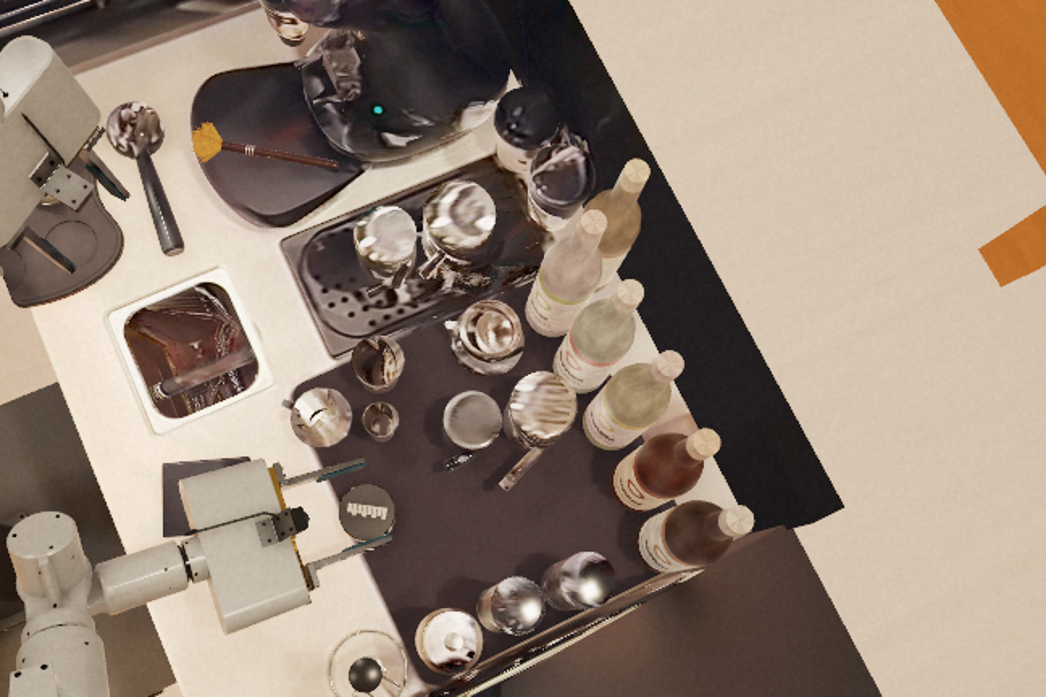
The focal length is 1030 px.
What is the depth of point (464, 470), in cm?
123.6
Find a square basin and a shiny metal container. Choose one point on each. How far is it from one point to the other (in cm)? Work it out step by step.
Square basin: at (194, 349), depth ~ 140.8 cm
Shiny metal container: at (544, 423), depth ~ 115.2 cm
Difference across the image ~ 47.1 cm
Depth difference = 140.8 - 115.2 = 25.6 cm
Straight-line distance = sqrt(difference across the image**2 + depth difference**2) = sqrt(47.1**2 + 25.6**2) = 53.6 cm
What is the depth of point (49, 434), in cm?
180.9
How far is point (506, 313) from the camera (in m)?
1.238
